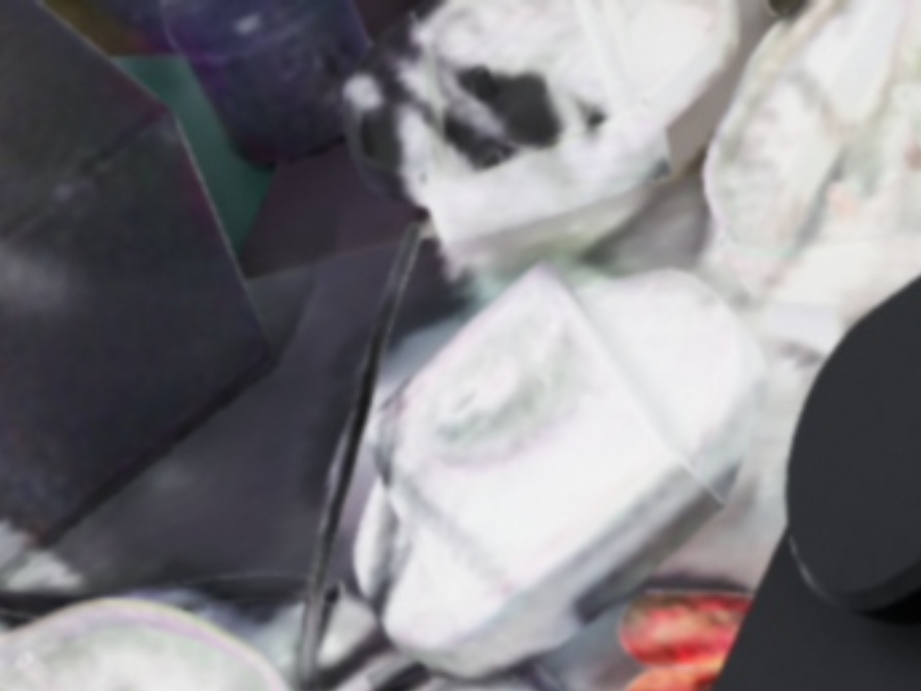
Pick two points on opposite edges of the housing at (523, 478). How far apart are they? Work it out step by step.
Real size ≈ 10.4 cm
Edge pixels: (372, 611), (725, 303)
Size in pixels = √((725 − 372)² + (611 − 303)²) = 468 px
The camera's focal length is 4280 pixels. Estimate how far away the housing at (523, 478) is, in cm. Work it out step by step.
Distance = focal length × real size ÷ size in pixels = 4280 × 10.4 ÷ 468 = 95.1 cm
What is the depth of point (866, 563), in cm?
53.7
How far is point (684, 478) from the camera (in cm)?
90.6
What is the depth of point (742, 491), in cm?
96.3
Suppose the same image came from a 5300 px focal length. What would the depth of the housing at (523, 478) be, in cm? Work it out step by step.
Distance = focal length × real size ÷ size in pixels = 5300 × 10.4 ÷ 468 = 117.8 cm
